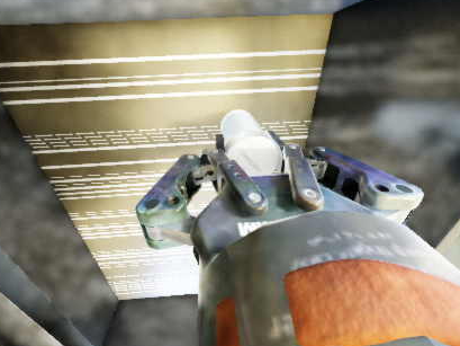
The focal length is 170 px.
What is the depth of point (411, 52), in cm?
11.5
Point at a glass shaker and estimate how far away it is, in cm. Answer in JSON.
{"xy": [240, 124], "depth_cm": 15.9}
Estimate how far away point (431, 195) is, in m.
0.109
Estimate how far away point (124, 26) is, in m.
0.177
